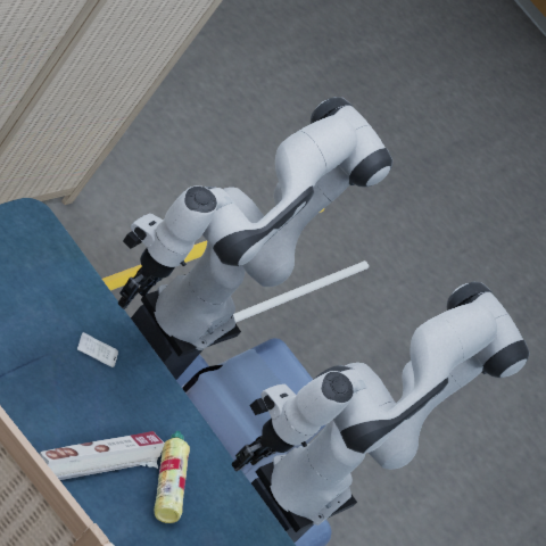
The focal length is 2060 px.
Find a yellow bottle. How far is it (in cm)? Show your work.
Position in the image: (175, 473)
Edges: (166, 523), (176, 438)
Size in pixels = √((176 − 166)² + (523 − 438)²) = 86 px
Physical size ≈ 20.1 cm
Distance = focal length × physical size / size in pixels = 2060 × 20.1 / 86 = 481.5 cm
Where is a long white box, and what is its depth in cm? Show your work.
Position in the image: (113, 460)
Edges: (100, 440), (106, 471)
Size in pixels = √((106 − 100)² + (471 − 440)²) = 32 px
Physical size ≈ 7.0 cm
Distance = focal length × physical size / size in pixels = 2060 × 7.0 / 32 = 450.6 cm
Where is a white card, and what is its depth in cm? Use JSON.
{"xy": [94, 348], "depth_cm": 473.0}
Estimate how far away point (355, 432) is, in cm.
416.7
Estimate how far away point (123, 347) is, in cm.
478.4
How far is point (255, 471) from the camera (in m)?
4.757
